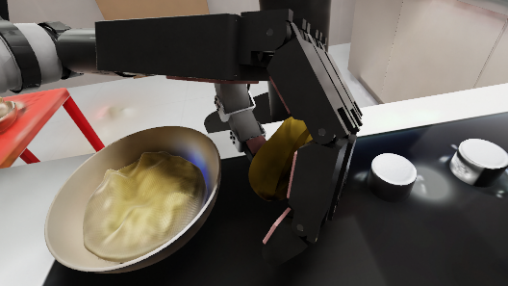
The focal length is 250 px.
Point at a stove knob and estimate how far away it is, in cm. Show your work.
Location: (479, 158)
Edges: (467, 183), (491, 142)
Apparent size = √((491 − 467)² + (183 − 142)²) = 48 px
True size ≈ 4.7 cm
Depth = focal length × true size / apparent size = 250 × 4.7 / 48 = 24.5 cm
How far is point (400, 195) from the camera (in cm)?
23.1
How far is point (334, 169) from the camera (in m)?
0.127
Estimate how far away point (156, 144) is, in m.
0.287
